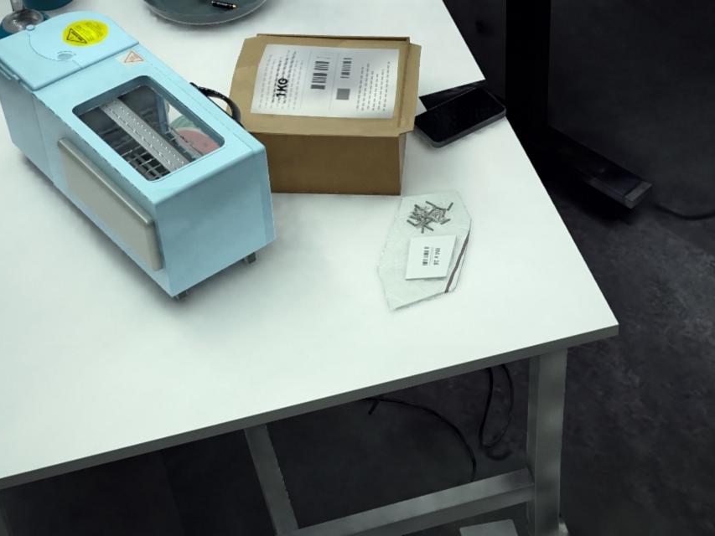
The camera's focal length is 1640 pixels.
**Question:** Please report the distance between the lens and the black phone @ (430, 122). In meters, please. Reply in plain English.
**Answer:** The depth of the black phone @ (430, 122) is 2.53m.

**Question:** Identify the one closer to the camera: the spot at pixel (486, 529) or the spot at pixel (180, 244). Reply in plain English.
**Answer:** Checking the spot at pixel (486, 529) against the spot at pixel (180, 244), the one with less depth is the spot at pixel (180, 244).

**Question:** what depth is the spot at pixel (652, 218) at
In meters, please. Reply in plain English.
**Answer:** The spot at pixel (652, 218) sits 3.47m from the camera.

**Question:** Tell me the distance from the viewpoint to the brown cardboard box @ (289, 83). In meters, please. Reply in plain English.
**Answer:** Seen from the camera, the brown cardboard box @ (289, 83) lies at a depth of 2.44m.

